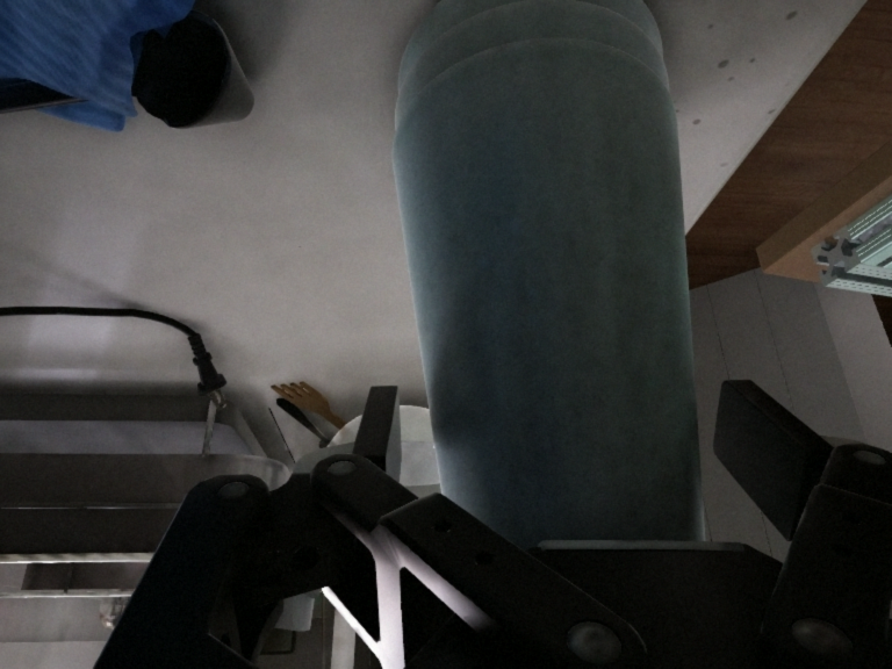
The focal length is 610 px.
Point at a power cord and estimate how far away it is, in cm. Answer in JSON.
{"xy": [202, 357], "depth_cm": 37.3}
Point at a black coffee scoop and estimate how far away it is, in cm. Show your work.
Pixel: (200, 56)
Edge pixels: (139, 102), (235, 55)
Size in the image = sqrt((235 - 139)^2 + (102 - 55)^2) = 107 px
True size ≈ 3.3 cm
Depth = focal length * true size / size in the image = 610 * 3.3 / 107 = 18.8 cm
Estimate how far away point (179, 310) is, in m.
0.347
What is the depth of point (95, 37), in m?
0.165
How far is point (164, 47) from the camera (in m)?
0.189
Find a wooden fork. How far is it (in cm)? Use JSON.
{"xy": [306, 396], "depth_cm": 46.6}
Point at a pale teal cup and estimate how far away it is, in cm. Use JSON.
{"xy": [581, 345], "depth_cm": 13.0}
